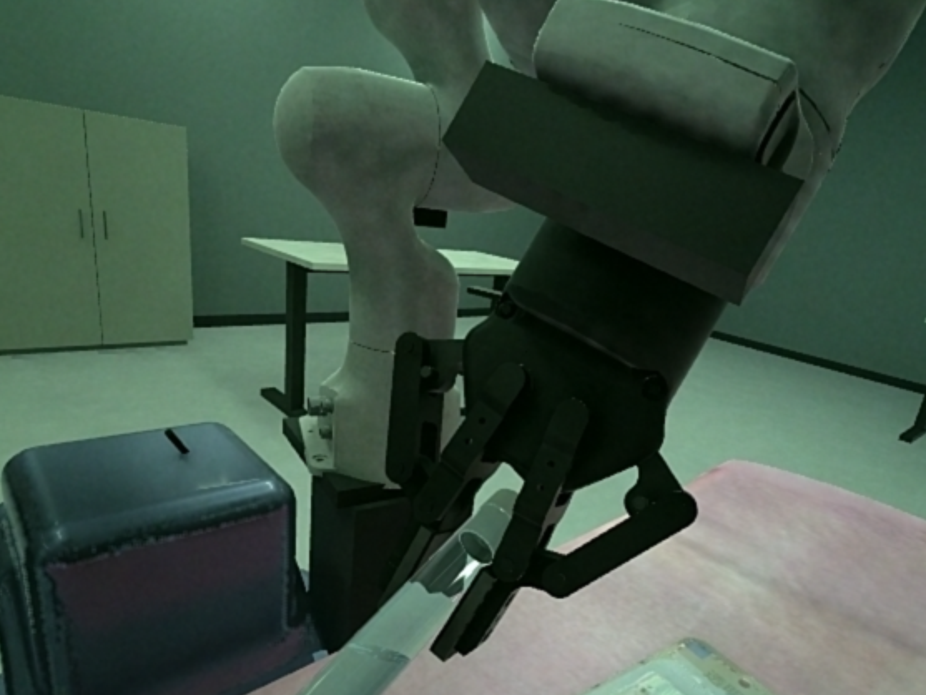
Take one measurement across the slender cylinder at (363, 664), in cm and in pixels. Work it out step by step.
Real size ≈ 2.0 cm
Opposite edges: (344, 645), (388, 689)
Size in pixels = sqrt((388 - 344)^2 + (689 - 645)^2) = 62 px
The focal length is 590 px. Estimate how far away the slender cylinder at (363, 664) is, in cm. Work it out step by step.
Distance from the camera = focal length * real size / size in pixels = 590 * 2.0 / 62 = 19.0 cm
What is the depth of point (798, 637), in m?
0.481
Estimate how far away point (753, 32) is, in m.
0.177
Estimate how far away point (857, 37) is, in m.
0.185
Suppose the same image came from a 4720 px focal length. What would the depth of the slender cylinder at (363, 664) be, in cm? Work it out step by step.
Distance from the camera = focal length * real size / size in pixels = 4720 * 2.0 / 62 = 152.3 cm
